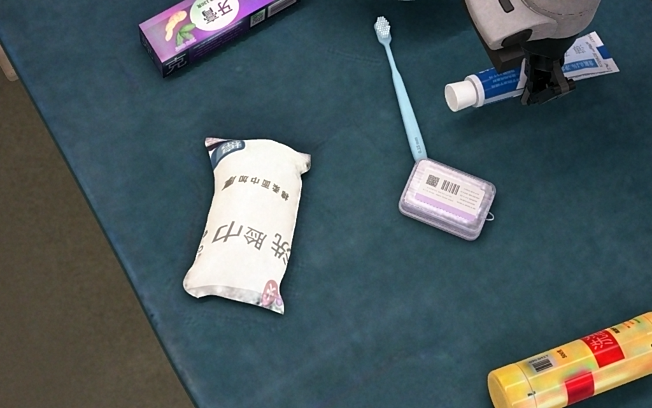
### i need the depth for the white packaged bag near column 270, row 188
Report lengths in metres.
Estimated at 1.41 meters.

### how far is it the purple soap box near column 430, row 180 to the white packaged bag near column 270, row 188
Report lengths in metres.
I get 0.18 meters.

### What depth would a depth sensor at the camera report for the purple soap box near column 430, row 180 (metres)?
Around 1.44 meters.

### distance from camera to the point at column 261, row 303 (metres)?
It's about 1.39 meters away.

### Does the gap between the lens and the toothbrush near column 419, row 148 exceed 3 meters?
No

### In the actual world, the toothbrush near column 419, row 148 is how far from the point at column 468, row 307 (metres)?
Close to 0.19 meters.

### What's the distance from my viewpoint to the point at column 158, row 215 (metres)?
1.44 meters.

